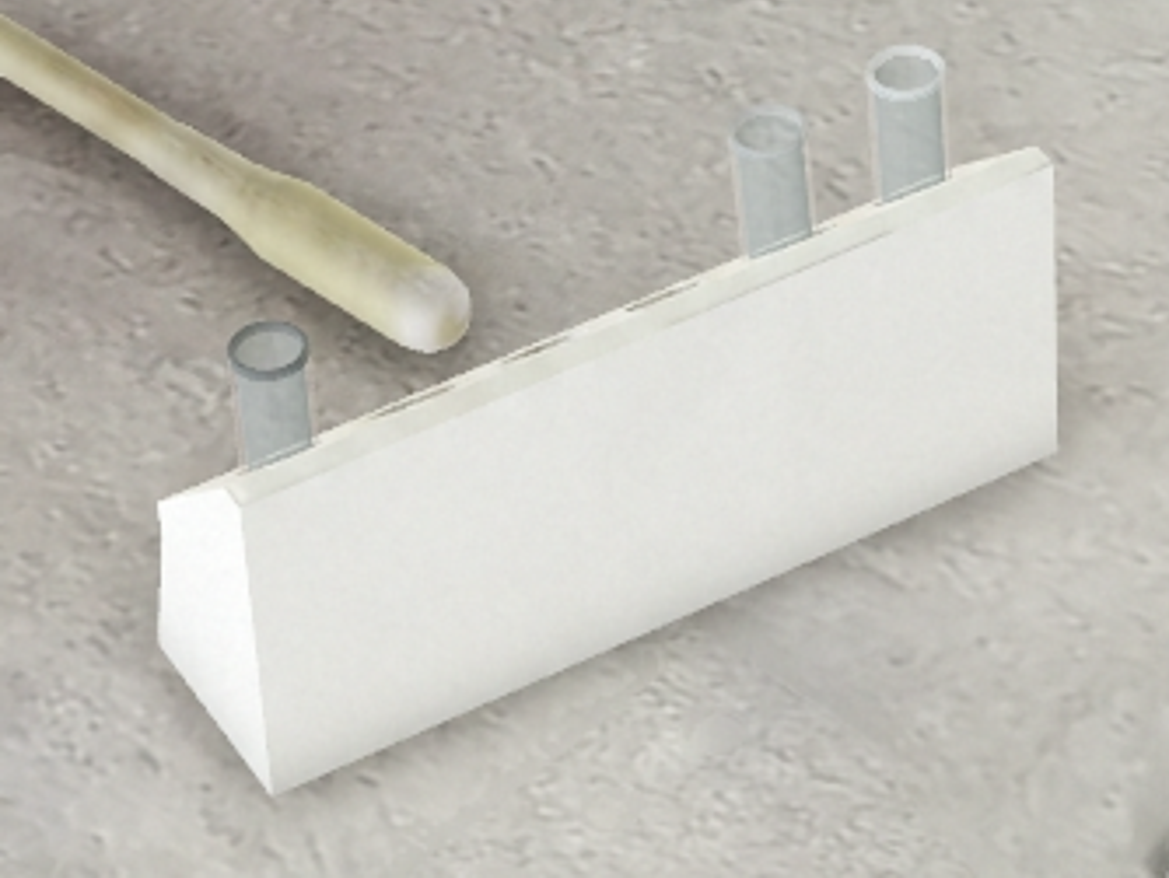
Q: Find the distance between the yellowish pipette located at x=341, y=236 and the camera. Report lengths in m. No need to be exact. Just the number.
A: 1.3
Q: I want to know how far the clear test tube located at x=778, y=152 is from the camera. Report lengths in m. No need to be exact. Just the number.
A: 1.2
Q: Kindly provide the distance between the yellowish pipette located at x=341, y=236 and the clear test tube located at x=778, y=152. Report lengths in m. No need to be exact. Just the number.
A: 0.1
